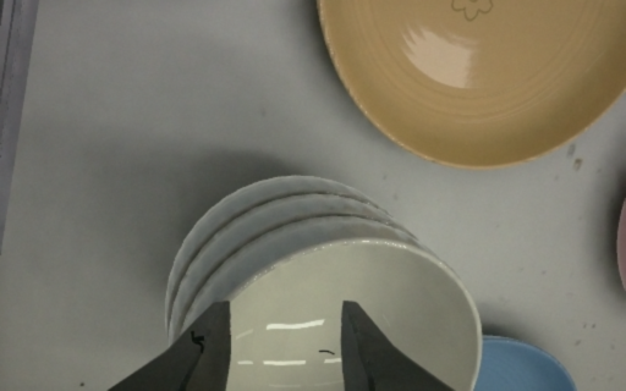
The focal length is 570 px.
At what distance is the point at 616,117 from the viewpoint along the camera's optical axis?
35.0 cm

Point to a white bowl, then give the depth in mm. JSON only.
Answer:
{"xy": [289, 186], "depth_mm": 235}

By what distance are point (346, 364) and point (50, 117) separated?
19.2 cm

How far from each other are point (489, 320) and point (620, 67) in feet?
0.566

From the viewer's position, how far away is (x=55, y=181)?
10.48 inches

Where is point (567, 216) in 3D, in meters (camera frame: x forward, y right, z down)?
(0.365, 0.163, 0.014)

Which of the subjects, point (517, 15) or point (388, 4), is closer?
point (388, 4)

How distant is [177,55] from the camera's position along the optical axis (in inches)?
10.37

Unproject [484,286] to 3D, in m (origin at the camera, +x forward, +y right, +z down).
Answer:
(0.364, 0.109, 0.058)

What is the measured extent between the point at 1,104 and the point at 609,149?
1.133 feet

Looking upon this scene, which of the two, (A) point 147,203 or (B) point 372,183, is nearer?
(A) point 147,203

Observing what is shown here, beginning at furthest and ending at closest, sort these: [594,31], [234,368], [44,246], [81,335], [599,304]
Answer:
[599,304] → [594,31] → [81,335] → [44,246] → [234,368]

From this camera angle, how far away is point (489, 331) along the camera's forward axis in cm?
37.8

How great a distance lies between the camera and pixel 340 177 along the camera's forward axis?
30.8 cm

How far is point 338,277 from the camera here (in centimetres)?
25.6

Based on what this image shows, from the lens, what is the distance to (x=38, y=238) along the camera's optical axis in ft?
0.894

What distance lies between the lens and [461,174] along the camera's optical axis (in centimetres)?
33.0

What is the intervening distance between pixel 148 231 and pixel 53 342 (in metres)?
0.076
